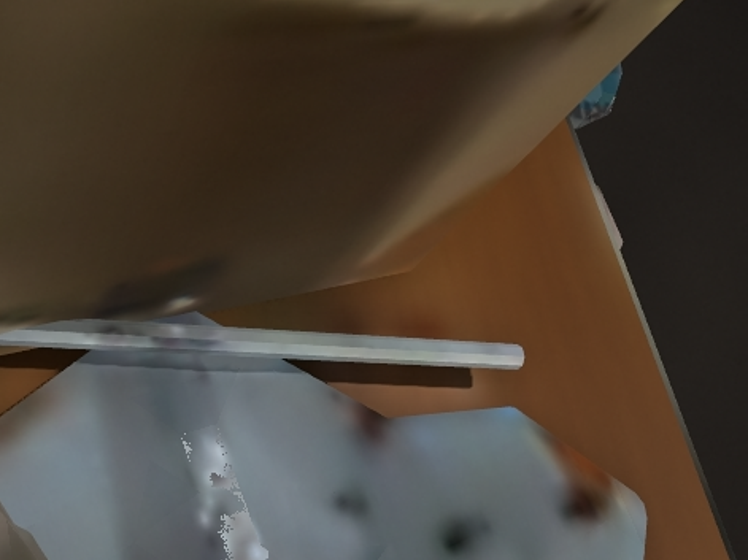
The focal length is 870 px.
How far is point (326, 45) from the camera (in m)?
0.135
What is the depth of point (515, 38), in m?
0.155
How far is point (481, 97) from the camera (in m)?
0.171
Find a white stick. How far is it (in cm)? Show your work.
Position in the image: (404, 352)
Endpoints: (12, 330), (523, 354)
Span in the image = √((523 − 12)² + (354 − 330)²) = 512 px
Physical span ≈ 13.2 cm
Distance = focal length × physical span / span in the image = 870 × 13.2 / 512 = 22.4 cm
